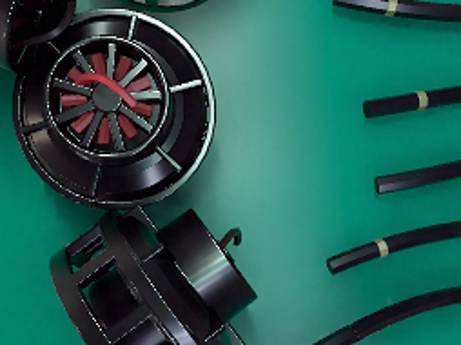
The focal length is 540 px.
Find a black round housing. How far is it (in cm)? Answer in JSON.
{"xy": [142, 135], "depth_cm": 9.9}
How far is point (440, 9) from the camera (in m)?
0.121
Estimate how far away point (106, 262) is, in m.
0.088
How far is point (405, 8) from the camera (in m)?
0.120
